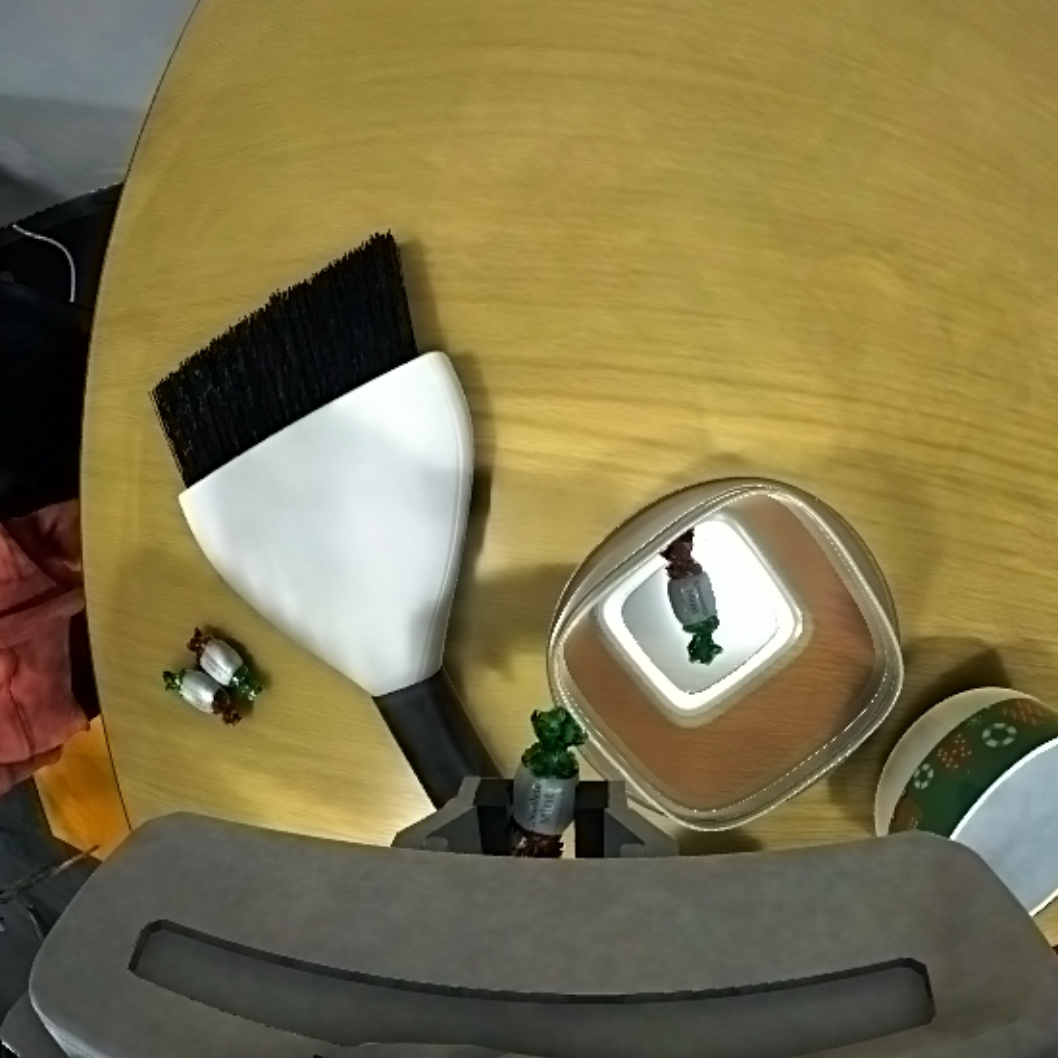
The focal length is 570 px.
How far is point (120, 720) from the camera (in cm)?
26.9
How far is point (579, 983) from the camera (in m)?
0.077
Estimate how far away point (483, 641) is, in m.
0.258
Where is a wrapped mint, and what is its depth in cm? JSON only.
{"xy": [545, 774], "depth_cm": 15.0}
